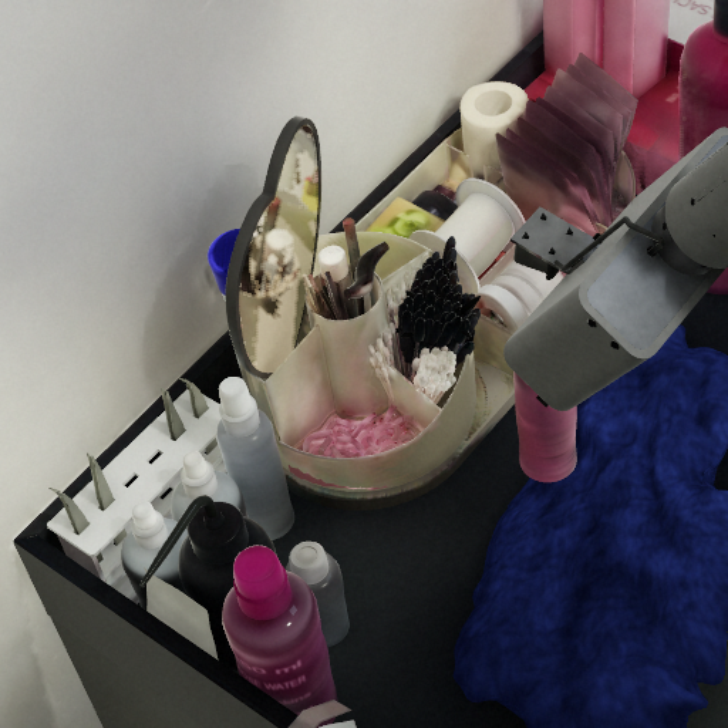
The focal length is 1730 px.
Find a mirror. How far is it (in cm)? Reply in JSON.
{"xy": [259, 317], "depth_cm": 102.7}
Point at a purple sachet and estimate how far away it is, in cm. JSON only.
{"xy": [569, 107], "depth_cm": 119.0}
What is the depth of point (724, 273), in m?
1.191
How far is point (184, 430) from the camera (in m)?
1.091
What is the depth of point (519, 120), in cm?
119.5
